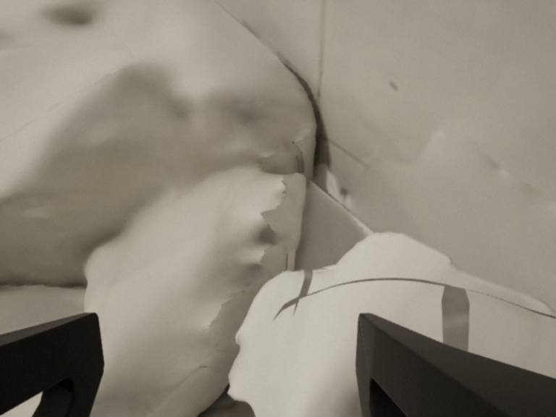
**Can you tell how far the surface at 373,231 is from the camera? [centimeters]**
~43.3 cm.

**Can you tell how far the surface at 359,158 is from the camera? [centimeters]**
~40.3 cm.

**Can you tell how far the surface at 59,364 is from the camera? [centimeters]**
~8.3 cm.

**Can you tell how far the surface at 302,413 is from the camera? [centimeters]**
~17.0 cm.

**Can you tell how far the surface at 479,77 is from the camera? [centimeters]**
~27.8 cm.

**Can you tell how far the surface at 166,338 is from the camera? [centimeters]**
~25.7 cm.

